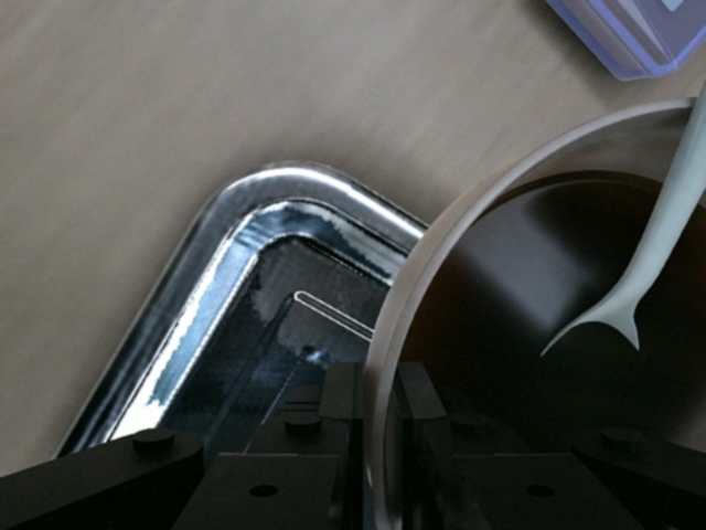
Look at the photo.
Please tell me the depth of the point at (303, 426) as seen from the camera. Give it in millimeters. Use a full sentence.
The z-distance from the camera to the point at (303, 426) is 88 mm.
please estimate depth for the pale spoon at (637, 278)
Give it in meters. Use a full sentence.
The pale spoon at (637, 278) appears at a camera distance of 0.135 m.
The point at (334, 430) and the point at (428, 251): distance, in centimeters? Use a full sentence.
The point at (334, 430) and the point at (428, 251) are 4.2 cm apart.
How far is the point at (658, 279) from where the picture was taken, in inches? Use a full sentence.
The z-distance from the camera to the point at (658, 279) is 6.2 in.
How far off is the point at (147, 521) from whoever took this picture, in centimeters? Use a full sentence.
From the viewpoint of this photo, the point at (147, 521) is 7.9 cm away.
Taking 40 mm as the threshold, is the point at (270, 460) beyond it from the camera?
yes
